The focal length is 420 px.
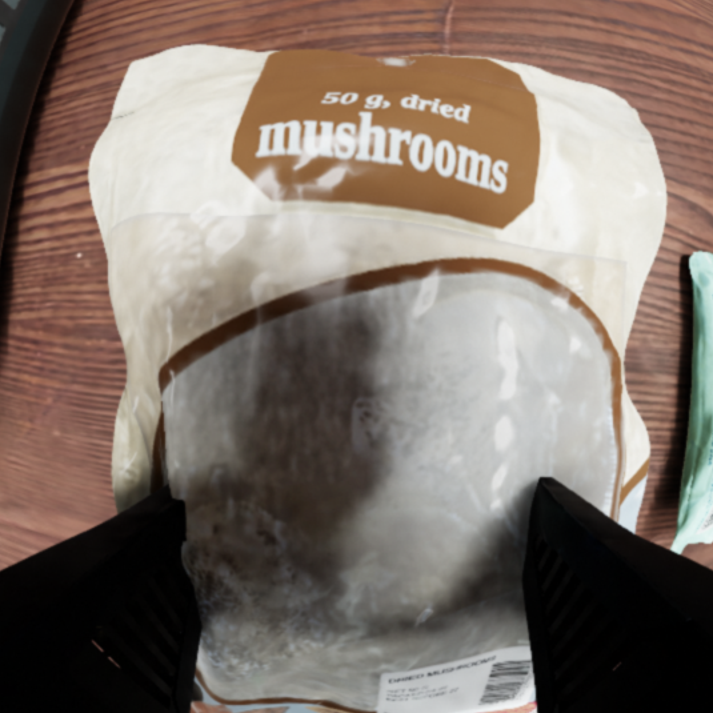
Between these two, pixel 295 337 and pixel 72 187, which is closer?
pixel 295 337

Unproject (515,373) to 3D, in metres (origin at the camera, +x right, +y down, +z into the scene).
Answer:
(0.035, 0.004, 0.087)

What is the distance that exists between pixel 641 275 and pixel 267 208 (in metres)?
0.09

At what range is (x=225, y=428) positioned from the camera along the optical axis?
0.252ft

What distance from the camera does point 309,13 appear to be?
0.431ft

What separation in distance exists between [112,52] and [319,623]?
0.23 m

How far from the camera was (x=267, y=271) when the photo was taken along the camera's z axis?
0.262ft

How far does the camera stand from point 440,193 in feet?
0.26

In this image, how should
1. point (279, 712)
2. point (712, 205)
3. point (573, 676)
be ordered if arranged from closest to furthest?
point (573, 676), point (279, 712), point (712, 205)

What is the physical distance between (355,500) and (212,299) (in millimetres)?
49

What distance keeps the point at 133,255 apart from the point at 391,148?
5.4 centimetres

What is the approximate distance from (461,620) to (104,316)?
0.525 feet

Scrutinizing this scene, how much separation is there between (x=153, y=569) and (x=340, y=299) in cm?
6.2

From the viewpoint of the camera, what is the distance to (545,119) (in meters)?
0.08

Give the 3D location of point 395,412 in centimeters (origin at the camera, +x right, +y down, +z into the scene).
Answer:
(0.8, 1.1, 8.3)

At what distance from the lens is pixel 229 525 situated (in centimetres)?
7.6

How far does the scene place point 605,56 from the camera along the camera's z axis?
12.8 centimetres

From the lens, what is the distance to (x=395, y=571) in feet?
0.27

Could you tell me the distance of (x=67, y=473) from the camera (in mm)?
152

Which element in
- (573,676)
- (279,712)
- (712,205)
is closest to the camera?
(573,676)

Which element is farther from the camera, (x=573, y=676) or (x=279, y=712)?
(x=279, y=712)

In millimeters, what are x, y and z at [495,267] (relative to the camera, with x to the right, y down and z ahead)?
(30, -20, 87)

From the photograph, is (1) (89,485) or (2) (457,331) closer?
(2) (457,331)
